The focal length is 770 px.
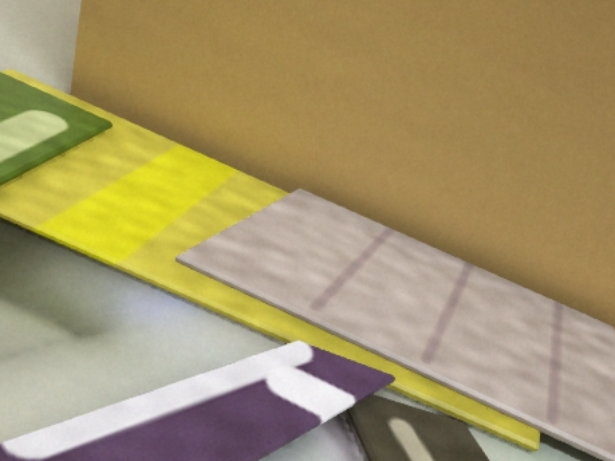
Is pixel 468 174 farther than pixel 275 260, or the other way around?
pixel 468 174

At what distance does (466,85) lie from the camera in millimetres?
255

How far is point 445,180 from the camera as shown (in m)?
0.270

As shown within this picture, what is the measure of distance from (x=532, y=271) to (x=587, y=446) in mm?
86

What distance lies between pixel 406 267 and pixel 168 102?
0.371 feet

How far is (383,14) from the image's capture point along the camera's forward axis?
25.5 centimetres

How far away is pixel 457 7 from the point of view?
0.246m

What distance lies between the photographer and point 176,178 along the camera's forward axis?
26.7 centimetres

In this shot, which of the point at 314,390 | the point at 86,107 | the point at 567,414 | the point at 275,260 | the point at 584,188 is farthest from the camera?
the point at 86,107

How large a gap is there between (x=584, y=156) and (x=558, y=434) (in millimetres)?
98

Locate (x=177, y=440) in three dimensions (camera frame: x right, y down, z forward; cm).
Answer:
(-2.6, 4.2, 15.6)

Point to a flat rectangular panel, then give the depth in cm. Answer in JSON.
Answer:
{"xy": [470, 353], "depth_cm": 22.0}

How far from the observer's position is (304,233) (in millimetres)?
255

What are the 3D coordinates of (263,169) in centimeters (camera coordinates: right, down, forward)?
(-1.7, -2.3, 29.4)

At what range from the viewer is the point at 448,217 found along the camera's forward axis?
0.276 meters

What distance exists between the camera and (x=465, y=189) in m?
0.269

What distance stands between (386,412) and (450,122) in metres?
0.114

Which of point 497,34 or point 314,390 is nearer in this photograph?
point 314,390
